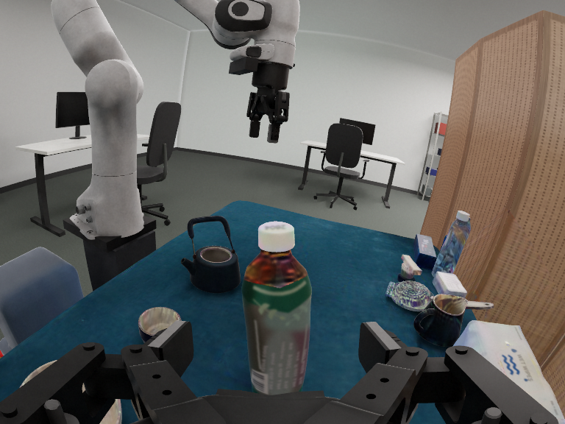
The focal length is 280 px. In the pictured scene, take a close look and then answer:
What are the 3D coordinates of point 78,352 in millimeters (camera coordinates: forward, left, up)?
(73, 73, -50)

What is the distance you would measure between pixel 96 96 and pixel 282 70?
36.3 centimetres

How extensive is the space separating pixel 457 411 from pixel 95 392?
0.131 m

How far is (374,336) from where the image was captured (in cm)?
10.7

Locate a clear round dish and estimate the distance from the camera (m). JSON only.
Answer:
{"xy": [411, 292], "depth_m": 0.494}

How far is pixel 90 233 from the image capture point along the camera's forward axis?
1.747 feet

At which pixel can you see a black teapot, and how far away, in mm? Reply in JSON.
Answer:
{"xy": [224, 266], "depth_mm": 466}

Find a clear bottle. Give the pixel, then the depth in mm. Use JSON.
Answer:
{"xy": [462, 235], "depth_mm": 566}

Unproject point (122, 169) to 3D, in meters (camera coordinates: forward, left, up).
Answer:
(0.533, 0.346, 0.092)

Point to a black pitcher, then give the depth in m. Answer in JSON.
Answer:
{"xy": [446, 325], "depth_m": 0.381}

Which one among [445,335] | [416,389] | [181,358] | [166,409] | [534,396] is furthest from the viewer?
[445,335]

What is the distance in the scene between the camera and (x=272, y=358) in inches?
9.13

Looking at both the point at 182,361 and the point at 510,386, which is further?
the point at 182,361

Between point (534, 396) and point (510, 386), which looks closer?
point (510, 386)

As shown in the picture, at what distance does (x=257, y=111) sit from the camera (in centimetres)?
58.6

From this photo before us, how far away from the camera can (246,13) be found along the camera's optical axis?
1.419 ft

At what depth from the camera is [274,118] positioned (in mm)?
522

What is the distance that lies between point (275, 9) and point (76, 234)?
0.680 m

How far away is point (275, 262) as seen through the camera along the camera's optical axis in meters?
0.221

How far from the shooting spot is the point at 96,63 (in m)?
0.461

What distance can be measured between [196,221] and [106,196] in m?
0.231
